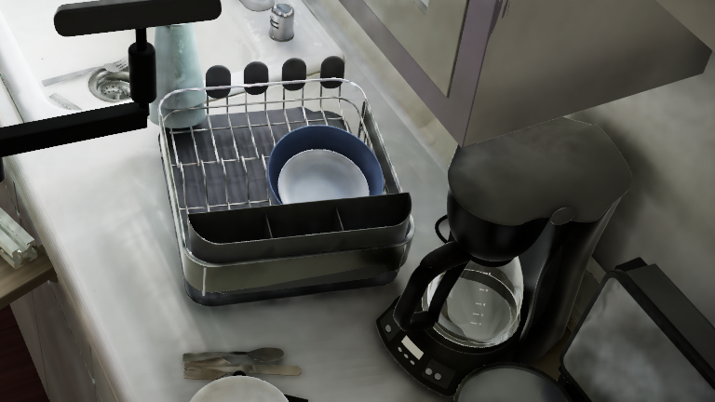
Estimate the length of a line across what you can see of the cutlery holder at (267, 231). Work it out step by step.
Physical span ≈ 30.9 cm
Opposite edges: (190, 239), (409, 217)
Apparent span = sqrt((409 - 190)^2 + (239 - 217)^2) = 220 px
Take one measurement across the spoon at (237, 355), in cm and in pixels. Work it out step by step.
Physical span ≈ 13.5 cm
Opposite edges: (182, 355), (283, 355)
Apparent span = 283 - 182 = 101 px
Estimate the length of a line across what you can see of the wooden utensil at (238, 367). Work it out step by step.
Physical span ≈ 12.5 cm
Opposite edges: (184, 370), (279, 365)
Apparent span = sqrt((279 - 184)^2 + (370 - 365)^2) = 95 px
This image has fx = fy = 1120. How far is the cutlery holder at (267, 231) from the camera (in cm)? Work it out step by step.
Distance from the camera = focal length * physical span / apparent span = 1120 * 30.9 / 220 = 157.3 cm
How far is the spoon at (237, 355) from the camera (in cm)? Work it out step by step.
Distance from the camera = focal length * physical span / apparent span = 1120 * 13.5 / 101 = 149.7 cm
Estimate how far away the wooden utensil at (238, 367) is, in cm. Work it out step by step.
Distance from the camera = focal length * physical span / apparent span = 1120 * 12.5 / 95 = 147.4 cm
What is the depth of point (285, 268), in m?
1.485
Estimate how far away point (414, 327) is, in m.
1.464
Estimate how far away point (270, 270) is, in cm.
148.0
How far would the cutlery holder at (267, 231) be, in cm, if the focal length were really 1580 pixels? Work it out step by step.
Distance from the camera = focal length * physical span / apparent span = 1580 * 30.9 / 220 = 221.9 cm
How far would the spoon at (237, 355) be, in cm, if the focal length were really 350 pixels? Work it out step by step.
Distance from the camera = focal length * physical span / apparent span = 350 * 13.5 / 101 = 46.8 cm
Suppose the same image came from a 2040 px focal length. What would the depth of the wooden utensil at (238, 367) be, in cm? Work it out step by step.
Distance from the camera = focal length * physical span / apparent span = 2040 * 12.5 / 95 = 268.4 cm
